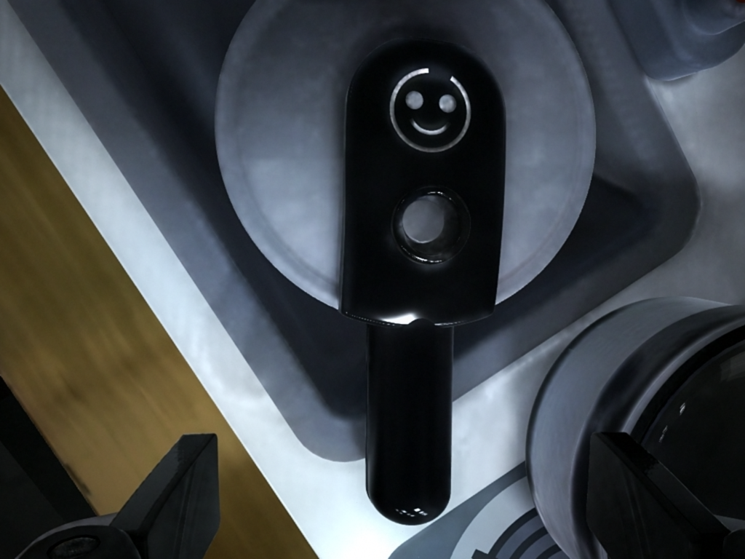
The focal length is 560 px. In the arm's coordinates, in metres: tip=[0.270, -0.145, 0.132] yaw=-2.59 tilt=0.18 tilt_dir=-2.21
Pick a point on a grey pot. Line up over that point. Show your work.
Grey pot: pixel (636, 332)
Where the gripper would land: (335, 333)
Offset right in the image ≈ 0.095 m
Offset up in the image ≈ 0.015 m
Image right, in the arm's axes = (cos(yaw), sin(yaw)) = (cos(-2.59), sin(-2.59)) = (-0.852, -0.524)
Image up, in the arm's axes = (-sin(yaw), cos(yaw)) = (0.524, -0.852)
Move = offset right * image right + offset up * image up = 0.095 * (-0.852, -0.524) + 0.015 * (0.524, -0.852) = (-0.073, -0.063) m
Target = tip + move = (0.270, -0.145) + (-0.073, -0.063) = (0.197, -0.208) m
Distance to move = sqrt((-0.073)^2 + (-0.063)^2) = 0.096 m
Lined up before the move (within 0.02 m)? 0.096 >= 0.02, so no
